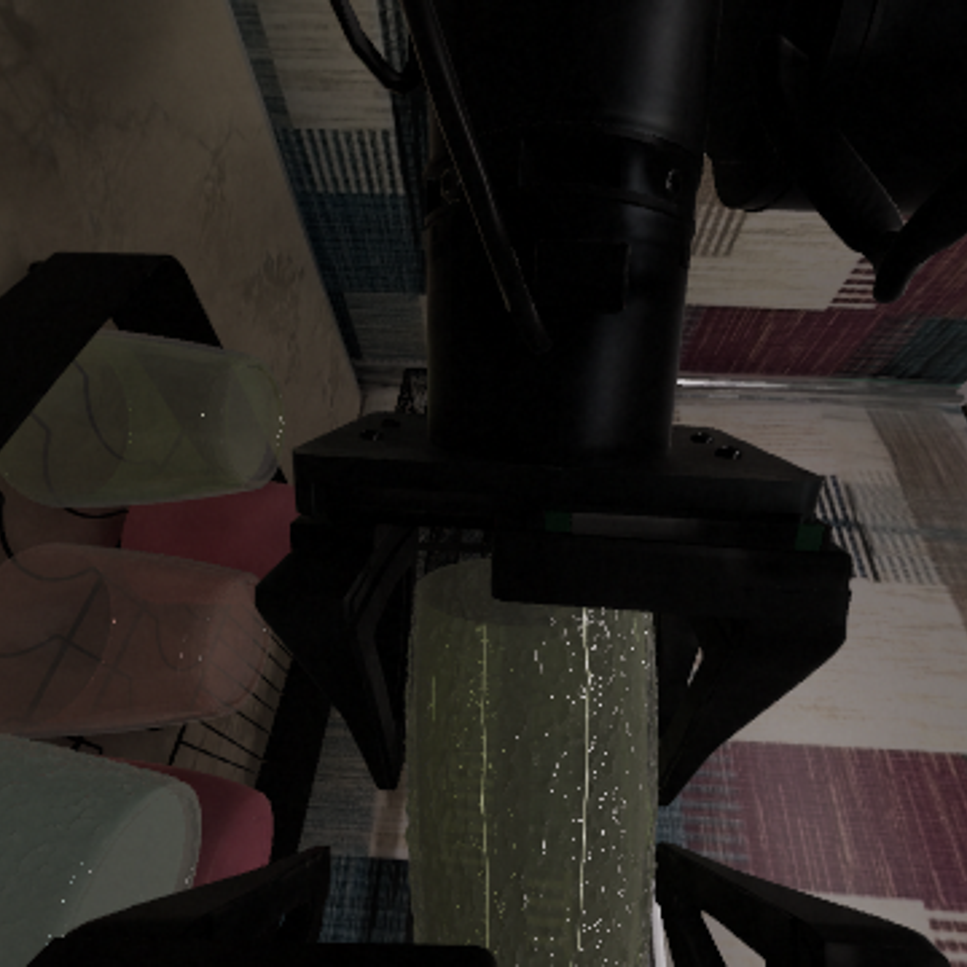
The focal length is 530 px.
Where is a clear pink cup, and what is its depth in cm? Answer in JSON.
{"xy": [143, 656], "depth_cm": 20.3}
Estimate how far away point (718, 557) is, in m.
0.10
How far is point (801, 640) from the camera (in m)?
0.10
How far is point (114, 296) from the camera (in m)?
0.21
